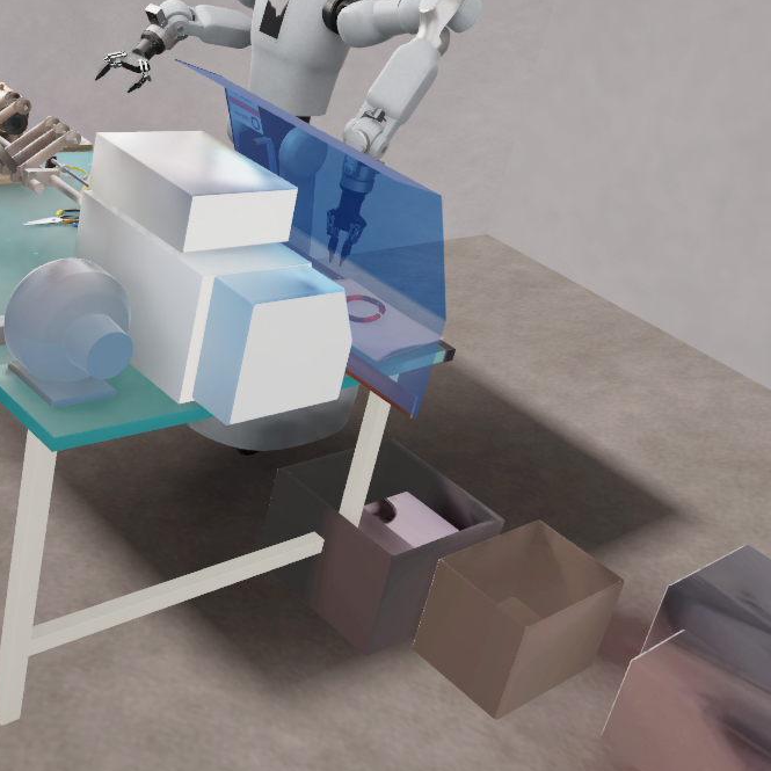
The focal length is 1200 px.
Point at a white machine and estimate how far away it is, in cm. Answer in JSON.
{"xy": [220, 231], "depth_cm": 214.4}
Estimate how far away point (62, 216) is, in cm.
278.3
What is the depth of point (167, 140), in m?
2.289
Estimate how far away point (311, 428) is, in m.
3.436
